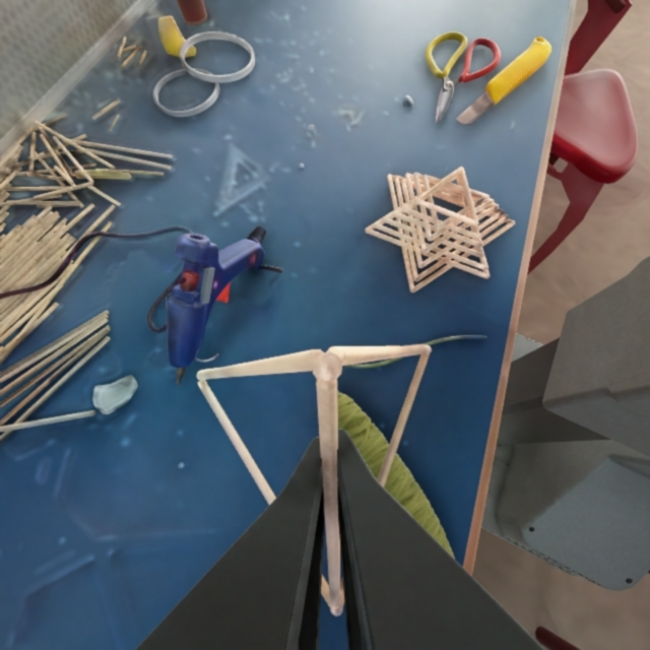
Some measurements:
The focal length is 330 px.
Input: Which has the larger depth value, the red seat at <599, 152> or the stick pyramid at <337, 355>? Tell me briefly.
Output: It's the red seat.
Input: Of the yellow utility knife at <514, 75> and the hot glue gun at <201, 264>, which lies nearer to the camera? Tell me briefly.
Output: Going with the hot glue gun.
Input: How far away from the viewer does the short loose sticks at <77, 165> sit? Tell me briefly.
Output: Approximately 371 mm.
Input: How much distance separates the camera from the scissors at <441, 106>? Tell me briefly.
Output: It's about 395 mm away.
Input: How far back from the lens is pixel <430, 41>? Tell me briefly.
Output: Looks like 451 mm.
